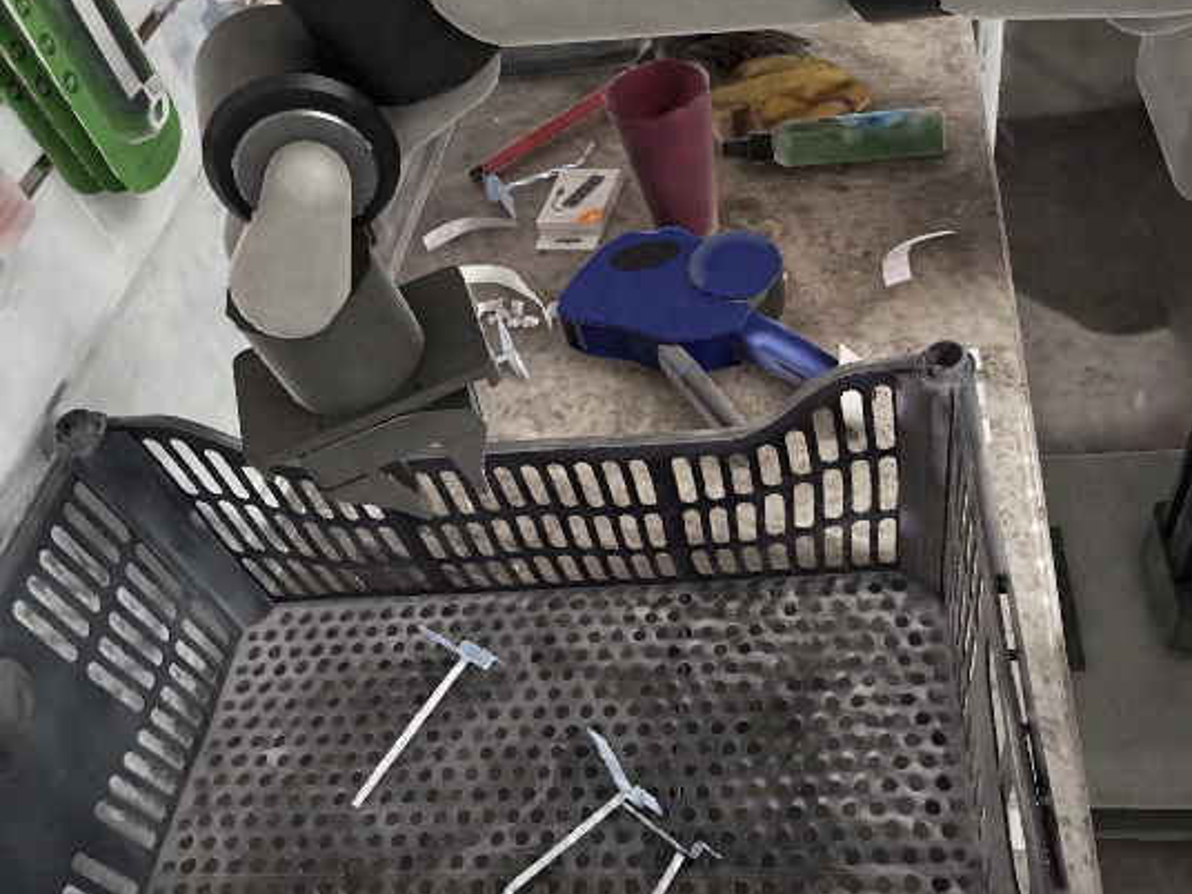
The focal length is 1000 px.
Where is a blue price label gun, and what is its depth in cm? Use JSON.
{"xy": [674, 274], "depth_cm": 77.0}
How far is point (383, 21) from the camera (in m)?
0.281
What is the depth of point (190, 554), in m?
0.623
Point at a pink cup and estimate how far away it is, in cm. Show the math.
Location: (674, 94)
Edge pixels: (622, 153), (713, 147)
Apparent size = √((713 − 622)² + (153 − 147)²) = 91 px
Actual size ≈ 7.3 cm
Distance from the camera = focal length × actual size / apparent size = 1000 × 7.3 / 91 = 80.2 cm
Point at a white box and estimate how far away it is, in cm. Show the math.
Location: (579, 196)
Edge pixels: (542, 209), (611, 209)
Apparent size = 611 − 542 = 69 px
Actual size ≈ 6.3 cm
Distance from the camera = focal length × actual size / apparent size = 1000 × 6.3 / 69 = 91.3 cm
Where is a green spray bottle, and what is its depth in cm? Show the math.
Location: (868, 145)
Edge pixels: (774, 144), (944, 129)
Apparent size = √((944 − 774)² + (144 − 129)²) = 171 px
Actual size ≈ 14.9 cm
Distance from the camera = focal length × actual size / apparent size = 1000 × 14.9 / 171 = 87.1 cm
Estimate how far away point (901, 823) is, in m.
0.532
